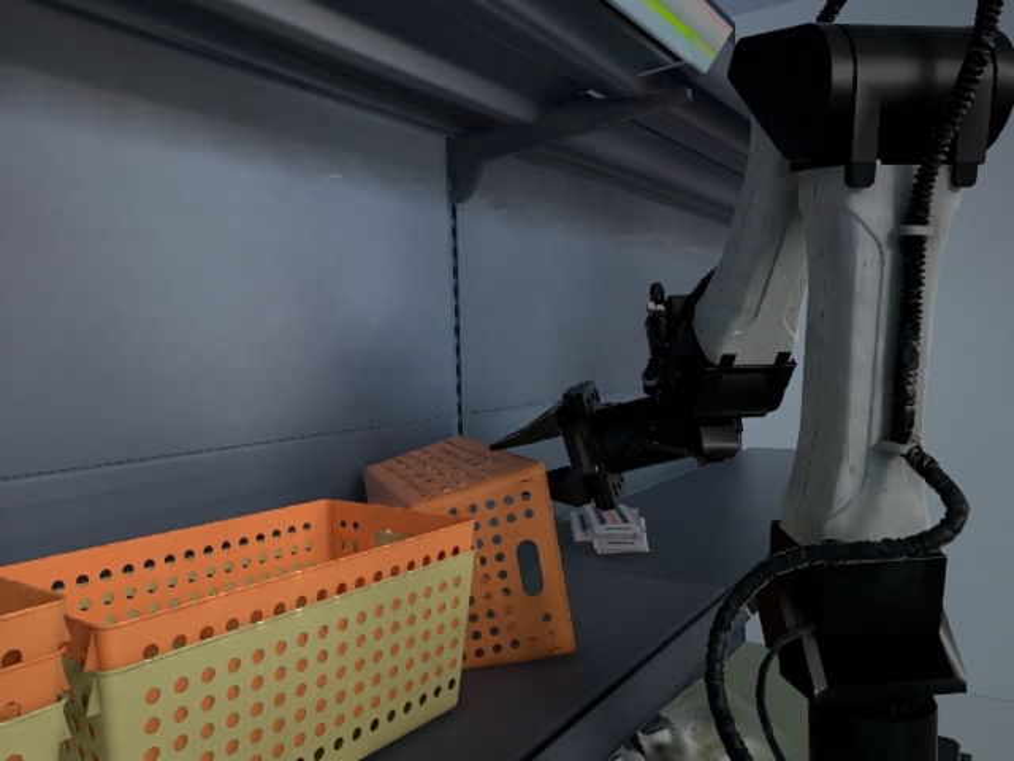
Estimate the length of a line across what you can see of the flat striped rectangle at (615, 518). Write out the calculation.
Real span: about 6.4 cm
Edges: (587, 520), (636, 518)
Apparent span = sqrt((636 - 587)^2 + (520 - 518)^2) = 49 px
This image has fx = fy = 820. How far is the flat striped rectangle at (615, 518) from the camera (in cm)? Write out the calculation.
Depth = focal length * real span / apparent span = 820 * 6.4 / 49 = 107.1 cm
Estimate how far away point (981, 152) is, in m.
0.381
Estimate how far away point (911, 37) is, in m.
0.376
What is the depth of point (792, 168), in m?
0.431
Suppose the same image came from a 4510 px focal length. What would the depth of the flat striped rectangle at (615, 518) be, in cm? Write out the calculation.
Depth = focal length * real span / apparent span = 4510 * 6.4 / 49 = 589.1 cm
